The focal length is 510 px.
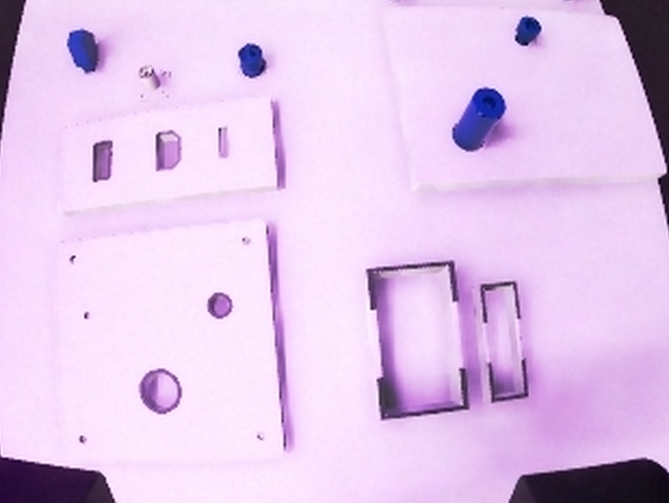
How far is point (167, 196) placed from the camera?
0.239m

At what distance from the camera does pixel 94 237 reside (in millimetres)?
234

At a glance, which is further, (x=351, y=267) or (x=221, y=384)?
(x=351, y=267)

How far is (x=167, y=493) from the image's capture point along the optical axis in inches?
8.60

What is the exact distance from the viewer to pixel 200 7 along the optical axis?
271mm

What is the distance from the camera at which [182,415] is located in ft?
0.715

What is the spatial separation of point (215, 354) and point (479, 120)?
0.158m

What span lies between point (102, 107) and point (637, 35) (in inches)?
13.53

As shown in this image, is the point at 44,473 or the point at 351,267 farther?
the point at 351,267

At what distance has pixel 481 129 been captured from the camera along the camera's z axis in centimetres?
21.7

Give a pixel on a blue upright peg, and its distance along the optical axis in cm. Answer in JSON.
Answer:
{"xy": [486, 120], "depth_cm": 20.9}

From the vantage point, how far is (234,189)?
0.787 feet

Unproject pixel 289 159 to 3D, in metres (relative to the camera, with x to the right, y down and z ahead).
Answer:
(-0.023, -0.046, 0.252)

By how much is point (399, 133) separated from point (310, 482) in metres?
0.178

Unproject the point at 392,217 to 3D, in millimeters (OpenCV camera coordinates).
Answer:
(29, -16, 247)

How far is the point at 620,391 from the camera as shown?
232 mm

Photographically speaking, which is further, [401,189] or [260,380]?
[401,189]

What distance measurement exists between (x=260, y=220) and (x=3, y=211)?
153 mm
